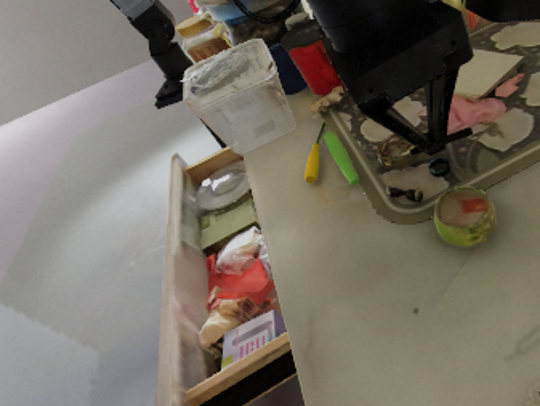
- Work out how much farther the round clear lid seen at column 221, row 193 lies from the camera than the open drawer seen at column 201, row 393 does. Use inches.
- 13.1 in
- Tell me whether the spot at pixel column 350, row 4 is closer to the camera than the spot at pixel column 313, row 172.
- yes
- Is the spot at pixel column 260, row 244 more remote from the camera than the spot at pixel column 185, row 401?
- yes
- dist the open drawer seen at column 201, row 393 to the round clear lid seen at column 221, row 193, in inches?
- 16.3 in
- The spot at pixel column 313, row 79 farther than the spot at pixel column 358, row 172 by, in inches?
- 5.8 in
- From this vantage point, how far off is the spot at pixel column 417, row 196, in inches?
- 12.5 in
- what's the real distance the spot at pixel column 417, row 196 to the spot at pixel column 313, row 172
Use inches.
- 5.3 in
